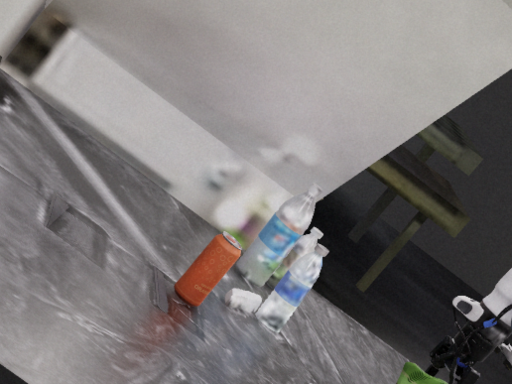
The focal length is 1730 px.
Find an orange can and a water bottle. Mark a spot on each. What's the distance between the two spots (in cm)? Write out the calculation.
Orange can: pixel (193, 282), depth ≈ 348.4 cm
Water bottle: pixel (290, 287), depth ≈ 374.6 cm
Gap across the image ≈ 20.8 cm
Depth gap = 374.6 - 348.4 = 26.2 cm
Distance = √(gap across the image² + depth gap²) = √(20.8² + 26.2²) = 33.5 cm
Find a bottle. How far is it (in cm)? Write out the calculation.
Location: (284, 231)
Opposite edges: (246, 279), (312, 193)
Size in pixels = √((312 - 246)² + (279 - 193)²) = 108 px
Physical size ≈ 24.9 cm
Depth = focal length × physical size / size in pixels = 1730 × 24.9 / 108 = 398.9 cm
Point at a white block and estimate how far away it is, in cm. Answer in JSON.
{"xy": [234, 296], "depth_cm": 369.1}
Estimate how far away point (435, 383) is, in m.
3.53
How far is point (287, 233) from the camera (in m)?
3.94
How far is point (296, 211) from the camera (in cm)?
392.8
